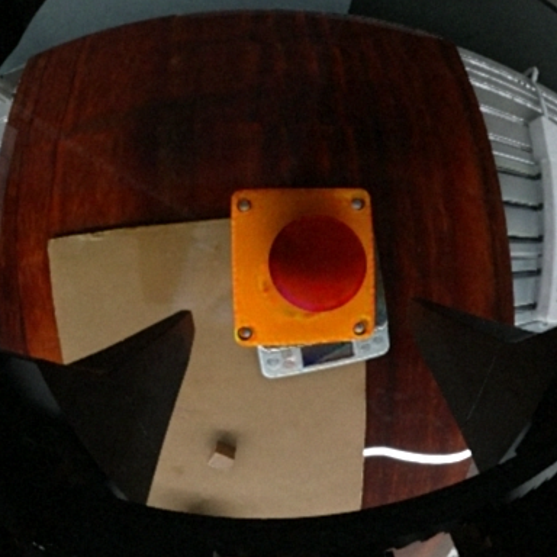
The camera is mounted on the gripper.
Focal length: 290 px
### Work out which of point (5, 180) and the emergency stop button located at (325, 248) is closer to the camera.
Pretty sure it's the emergency stop button located at (325, 248).

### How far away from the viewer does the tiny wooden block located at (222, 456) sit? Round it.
Approximately 21 centimeters.

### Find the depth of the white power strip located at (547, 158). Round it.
21 centimeters.

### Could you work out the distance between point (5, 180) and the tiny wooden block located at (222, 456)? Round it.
They're about 39 centimeters apart.

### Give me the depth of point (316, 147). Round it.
Depth: 23 centimeters.

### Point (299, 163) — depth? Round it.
23 centimeters.

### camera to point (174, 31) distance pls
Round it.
That's 22 centimeters.

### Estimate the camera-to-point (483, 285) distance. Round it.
Roughly 24 centimeters from the viewpoint.

